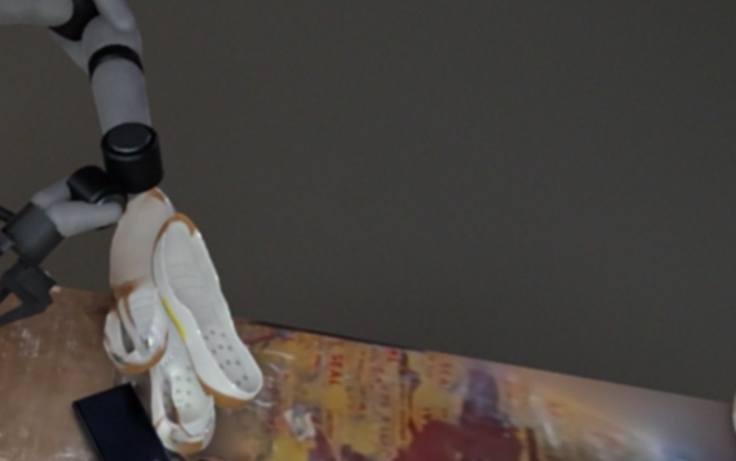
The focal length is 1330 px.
From where this photo was taken, how far away is the spot at pixel (8, 236)? Give it in centimetres. Number only.
143
How far off is the spot at pixel (115, 203) from whoever took this picture? Give it in centimetres. Number only.
147
400 cm — is the spot at pixel (135, 428) closer than that to the camera? Answer yes or no.
yes
